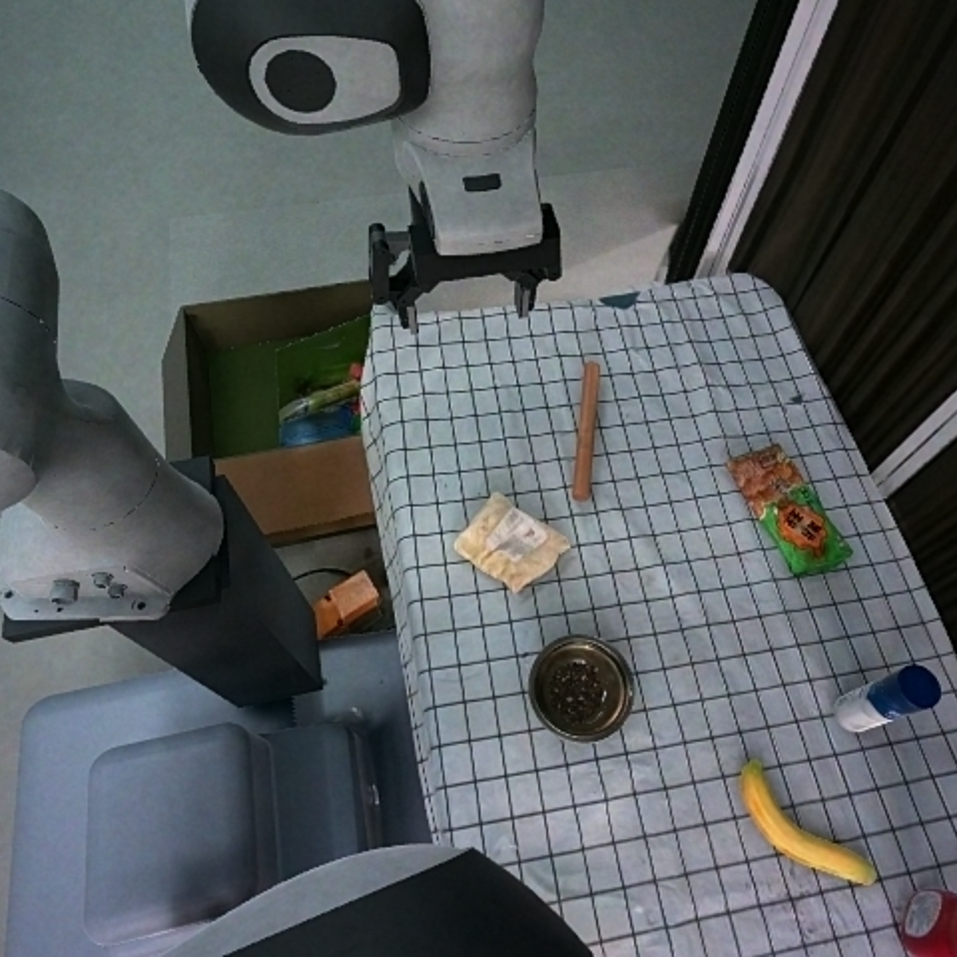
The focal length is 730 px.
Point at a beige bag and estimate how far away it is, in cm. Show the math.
Pixel: (529, 547)
Edges: (475, 516), (546, 571)
Size in pixels = sqrt((546 - 475)^2 + (571 - 516)^2) = 90 px
Real size: about 12.6 cm
Distance from the camera = focal length * real size / size in pixels = 730 * 12.6 / 90 = 102.2 cm
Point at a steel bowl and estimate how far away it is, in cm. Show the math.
Pixel: (613, 662)
Edges: (582, 634), (582, 743)
Size in pixels = 743 - 634 = 109 px
Real size: about 13.3 cm
Distance from the camera = focal length * real size / size in pixels = 730 * 13.3 / 109 = 89.1 cm
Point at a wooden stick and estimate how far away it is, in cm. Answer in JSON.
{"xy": [581, 495], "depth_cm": 105.2}
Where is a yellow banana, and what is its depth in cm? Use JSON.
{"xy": [776, 828], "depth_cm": 85.5}
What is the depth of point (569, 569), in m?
1.020
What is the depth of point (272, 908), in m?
0.145
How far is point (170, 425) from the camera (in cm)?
154.9
